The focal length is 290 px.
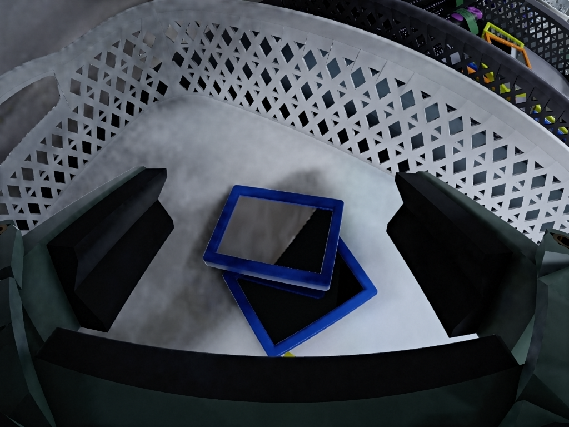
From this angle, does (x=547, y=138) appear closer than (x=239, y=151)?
Yes

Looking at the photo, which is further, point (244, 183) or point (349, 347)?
point (244, 183)

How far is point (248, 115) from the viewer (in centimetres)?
16.7

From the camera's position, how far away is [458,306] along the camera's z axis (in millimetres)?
53

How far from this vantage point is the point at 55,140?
0.572ft

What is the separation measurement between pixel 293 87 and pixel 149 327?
0.437 feet

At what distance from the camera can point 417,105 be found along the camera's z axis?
114mm

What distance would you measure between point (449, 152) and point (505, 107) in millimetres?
36

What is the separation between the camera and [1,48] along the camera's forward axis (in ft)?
0.322

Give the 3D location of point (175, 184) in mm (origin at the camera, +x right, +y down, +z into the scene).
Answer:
(-57, -15, 146)

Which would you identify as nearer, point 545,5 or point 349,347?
point 349,347

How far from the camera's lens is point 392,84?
0.113m

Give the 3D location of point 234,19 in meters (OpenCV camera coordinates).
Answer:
(-0.025, -0.097, 0.124)

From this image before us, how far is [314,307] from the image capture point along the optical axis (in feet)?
0.377

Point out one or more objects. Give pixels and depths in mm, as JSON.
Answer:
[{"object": "small blue mirror", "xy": [251, 227], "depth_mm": 126}]

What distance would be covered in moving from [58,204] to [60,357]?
16.2 centimetres

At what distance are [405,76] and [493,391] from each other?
4.70 inches

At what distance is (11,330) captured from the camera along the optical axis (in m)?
0.018
